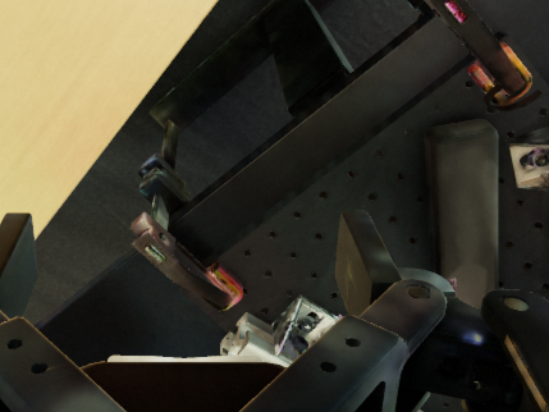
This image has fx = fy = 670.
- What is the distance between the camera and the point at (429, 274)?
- The point at (429, 274) sits about 0.168 meters away.
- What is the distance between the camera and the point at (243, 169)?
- The point at (243, 169) sits about 0.509 meters away.
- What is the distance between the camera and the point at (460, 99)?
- The point at (460, 99) sits about 0.481 meters away.
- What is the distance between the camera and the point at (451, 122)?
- The point at (451, 122) sits about 0.489 meters away.
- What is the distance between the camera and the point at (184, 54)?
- The point at (184, 54) sits about 1.236 meters away.
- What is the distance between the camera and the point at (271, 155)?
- The point at (271, 155) sits about 0.505 meters away.
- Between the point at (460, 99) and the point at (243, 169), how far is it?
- I get 0.160 meters.
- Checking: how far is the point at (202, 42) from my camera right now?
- Estimated at 1.228 meters.
